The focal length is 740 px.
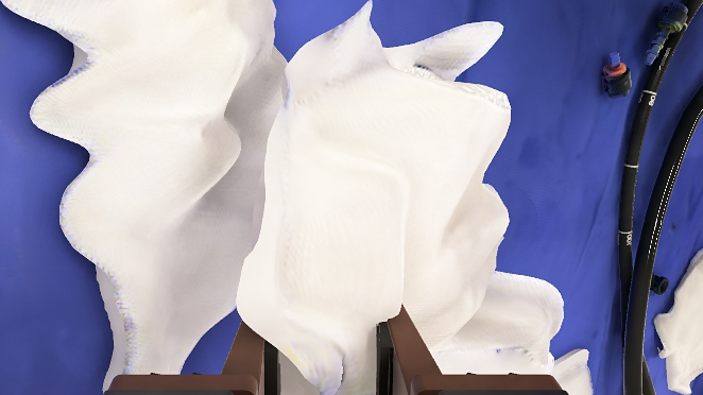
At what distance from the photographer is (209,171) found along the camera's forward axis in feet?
0.922

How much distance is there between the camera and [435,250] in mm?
209

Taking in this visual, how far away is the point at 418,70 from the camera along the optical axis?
0.228m

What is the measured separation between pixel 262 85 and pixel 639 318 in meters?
0.379

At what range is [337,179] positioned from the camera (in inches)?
7.17

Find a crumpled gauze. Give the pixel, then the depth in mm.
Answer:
[363, 141], 199 mm

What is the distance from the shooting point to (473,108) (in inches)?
7.91

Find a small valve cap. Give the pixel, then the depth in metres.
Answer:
(618, 85), 0.481 metres

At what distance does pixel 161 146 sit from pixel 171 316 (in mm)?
73

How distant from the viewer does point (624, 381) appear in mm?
572

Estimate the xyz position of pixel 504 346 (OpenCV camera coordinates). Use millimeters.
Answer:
(53, 51, 260)

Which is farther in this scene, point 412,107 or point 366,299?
point 412,107

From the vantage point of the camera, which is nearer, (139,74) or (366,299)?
(366,299)

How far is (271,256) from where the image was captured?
0.169 m

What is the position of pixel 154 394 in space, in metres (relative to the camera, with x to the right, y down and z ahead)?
(-0.035, 0.035, 0.130)

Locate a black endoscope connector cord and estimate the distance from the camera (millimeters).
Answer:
[654, 207], 547 millimeters

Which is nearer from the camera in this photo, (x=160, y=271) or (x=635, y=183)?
(x=160, y=271)

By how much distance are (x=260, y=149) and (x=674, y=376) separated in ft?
1.709

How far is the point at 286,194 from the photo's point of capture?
17.5 centimetres
